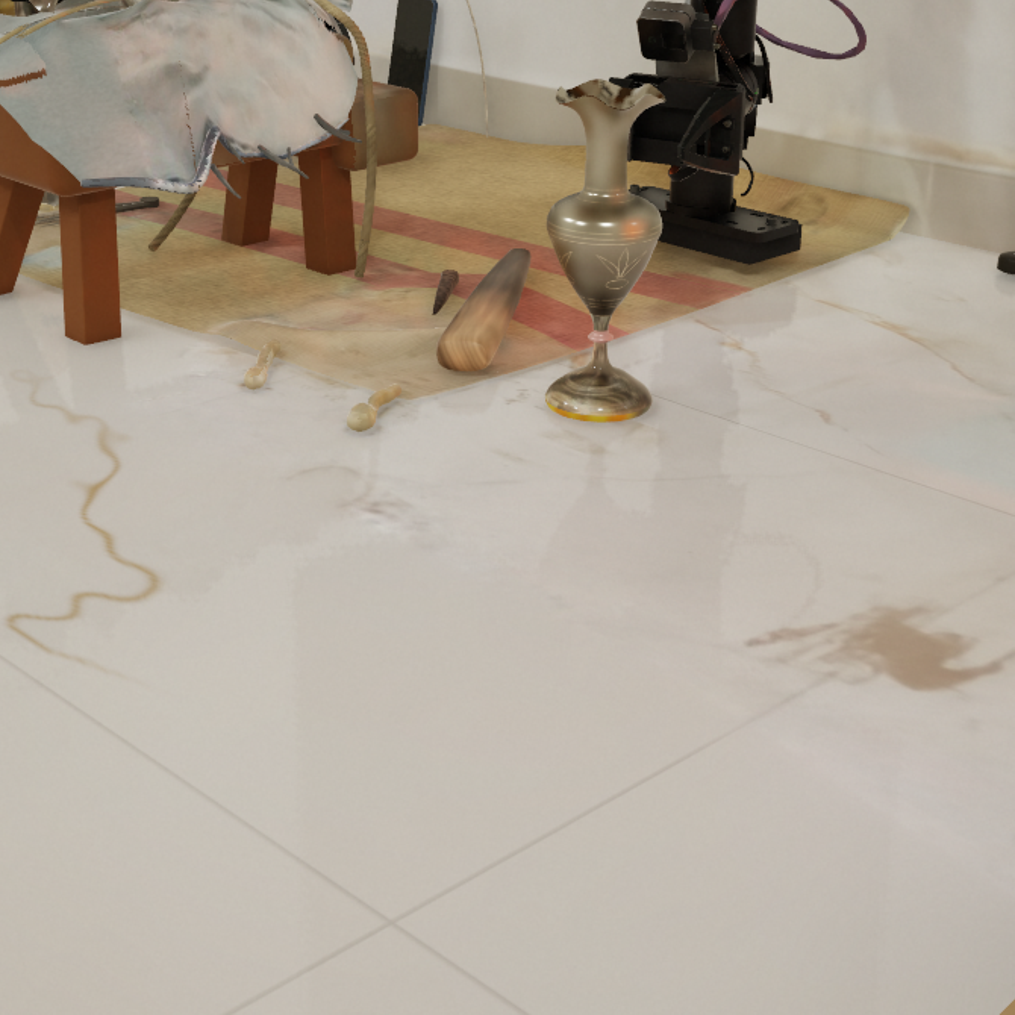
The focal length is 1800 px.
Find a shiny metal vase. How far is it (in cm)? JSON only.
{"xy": [617, 226], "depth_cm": 131.6}
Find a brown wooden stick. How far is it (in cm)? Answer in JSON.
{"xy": [465, 343], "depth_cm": 144.9}
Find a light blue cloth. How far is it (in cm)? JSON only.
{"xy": [288, 65], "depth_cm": 159.7}
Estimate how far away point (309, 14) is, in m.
1.624
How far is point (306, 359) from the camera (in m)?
1.490
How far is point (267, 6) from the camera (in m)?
1.602
